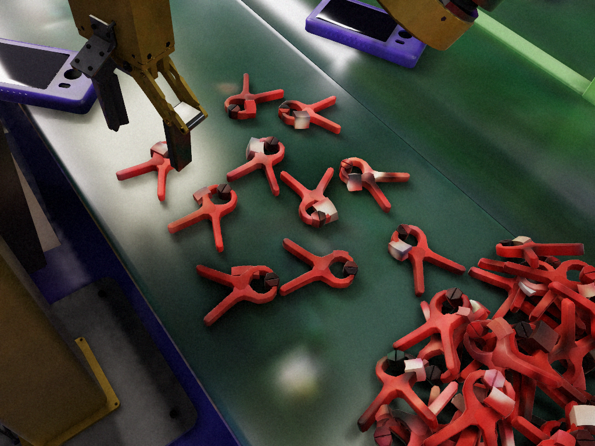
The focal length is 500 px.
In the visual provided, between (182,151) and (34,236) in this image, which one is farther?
(34,236)

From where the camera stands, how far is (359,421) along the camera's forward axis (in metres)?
0.449

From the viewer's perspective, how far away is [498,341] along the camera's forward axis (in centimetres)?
47.3

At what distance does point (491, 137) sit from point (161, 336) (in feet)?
2.868

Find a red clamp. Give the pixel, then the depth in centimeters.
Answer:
[161, 148], 64.3 centimeters

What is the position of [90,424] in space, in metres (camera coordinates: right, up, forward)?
(-0.435, -0.425, 1.043)

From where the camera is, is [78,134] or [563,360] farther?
[78,134]

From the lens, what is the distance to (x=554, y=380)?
0.439m

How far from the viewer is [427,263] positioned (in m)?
0.593

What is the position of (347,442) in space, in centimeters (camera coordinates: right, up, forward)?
(4.7, -20.7, 46.8)

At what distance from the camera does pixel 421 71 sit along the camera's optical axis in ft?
2.671

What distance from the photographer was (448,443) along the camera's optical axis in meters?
0.434

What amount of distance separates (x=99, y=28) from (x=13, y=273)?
0.375m

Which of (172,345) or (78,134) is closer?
(78,134)

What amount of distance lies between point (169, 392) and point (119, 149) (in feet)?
2.149

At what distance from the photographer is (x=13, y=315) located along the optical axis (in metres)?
0.676

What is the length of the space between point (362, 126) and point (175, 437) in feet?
2.515

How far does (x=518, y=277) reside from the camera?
548mm
